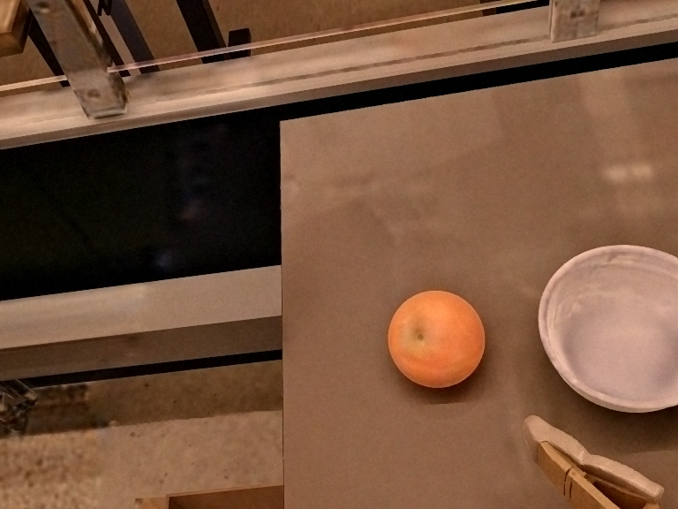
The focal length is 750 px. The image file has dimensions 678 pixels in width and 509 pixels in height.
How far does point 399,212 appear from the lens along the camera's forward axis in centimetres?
70.2

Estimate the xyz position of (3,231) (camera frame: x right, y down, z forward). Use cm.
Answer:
(-50.3, -3.4, 113.0)

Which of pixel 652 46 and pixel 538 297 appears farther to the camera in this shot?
pixel 652 46

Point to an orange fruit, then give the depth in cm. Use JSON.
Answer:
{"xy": [440, 337], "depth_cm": 55.0}

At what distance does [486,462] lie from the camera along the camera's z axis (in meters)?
0.563

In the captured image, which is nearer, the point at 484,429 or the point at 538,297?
the point at 484,429

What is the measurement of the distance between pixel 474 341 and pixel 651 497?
179mm

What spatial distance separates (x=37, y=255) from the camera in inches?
46.68

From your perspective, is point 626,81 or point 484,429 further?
point 626,81

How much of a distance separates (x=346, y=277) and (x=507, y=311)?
14.4 centimetres

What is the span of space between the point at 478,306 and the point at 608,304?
10.4 centimetres

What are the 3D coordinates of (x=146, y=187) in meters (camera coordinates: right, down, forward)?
(-0.271, -0.094, 1.056)

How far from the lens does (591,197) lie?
673 millimetres

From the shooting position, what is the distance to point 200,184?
105.4cm

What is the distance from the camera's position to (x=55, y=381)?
61.87 inches

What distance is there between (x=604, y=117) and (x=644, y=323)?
0.229 meters

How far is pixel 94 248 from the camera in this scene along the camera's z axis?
1.176m

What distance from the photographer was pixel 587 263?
1.862 ft
